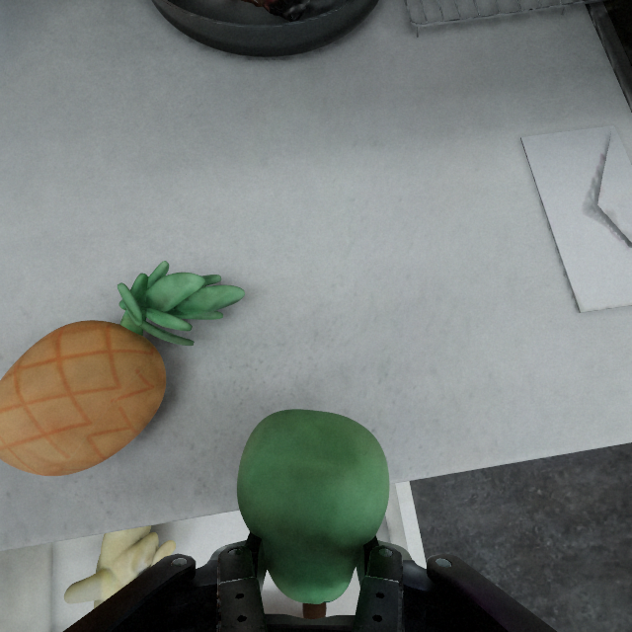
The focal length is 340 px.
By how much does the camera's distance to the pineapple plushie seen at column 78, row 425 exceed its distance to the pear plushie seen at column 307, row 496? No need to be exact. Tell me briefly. Depth difference is 2 inches.
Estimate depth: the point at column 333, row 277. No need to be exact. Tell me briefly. Approximately 11 inches.
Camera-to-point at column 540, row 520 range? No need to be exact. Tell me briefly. Maybe 41 inches.
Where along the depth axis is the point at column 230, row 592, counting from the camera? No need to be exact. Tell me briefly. Around 4 inches.
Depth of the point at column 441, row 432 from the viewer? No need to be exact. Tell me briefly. It's about 10 inches away.
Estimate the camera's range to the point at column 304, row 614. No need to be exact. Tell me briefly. Roughly 6 inches.
